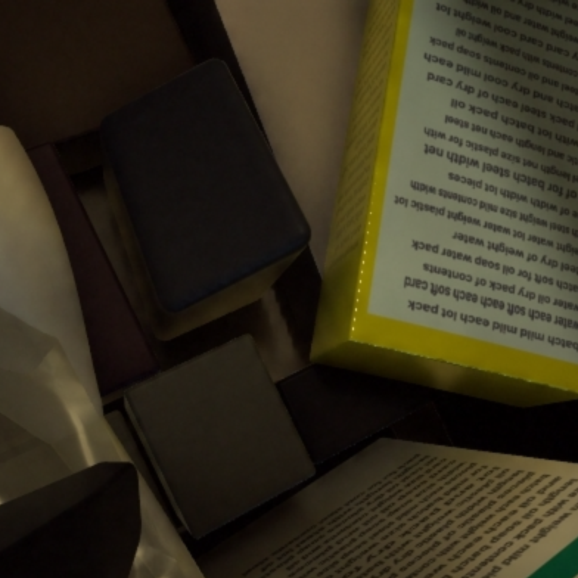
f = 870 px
Query: By how much should the gripper move forward to bring its tips level with the point at [512, 2] in centimetres?
Result: About 6.4 centimeters.
Query: How far to the left or right of where the gripper is pointing is the point at [512, 2] in centimetres?
Result: That's 1.1 centimeters right.
Query: How far above or below the gripper's pointing line does the point at [512, 2] sit in the in-hand camera in centimetres?
Result: The point at [512, 2] is 6.4 centimeters up.
